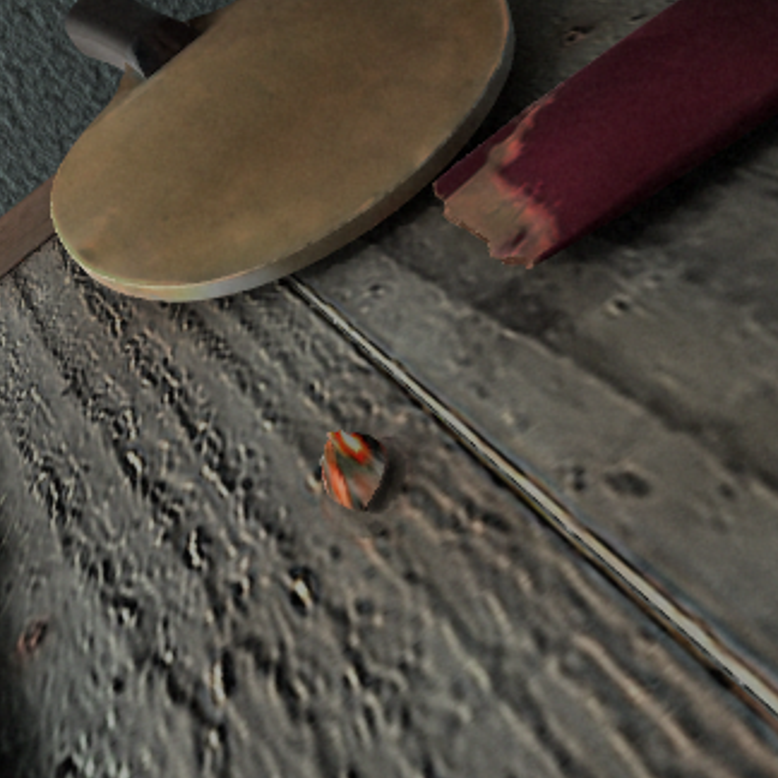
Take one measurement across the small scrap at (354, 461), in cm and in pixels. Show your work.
Actual size ≈ 1.4 cm
Opposite edges: (340, 504), (363, 435)
Apparent size = sqrt((363 - 340)^2 + (504 - 435)^2) = 73 px
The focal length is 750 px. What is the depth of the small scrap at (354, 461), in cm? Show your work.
Depth = focal length * actual size / apparent size = 750 * 1.4 / 73 = 14.4 cm
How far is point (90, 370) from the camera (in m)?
0.21
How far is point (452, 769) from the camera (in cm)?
10.9
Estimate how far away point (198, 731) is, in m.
0.13
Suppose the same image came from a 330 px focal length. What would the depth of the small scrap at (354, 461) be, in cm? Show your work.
Depth = focal length * actual size / apparent size = 330 * 1.4 / 73 = 6.3 cm
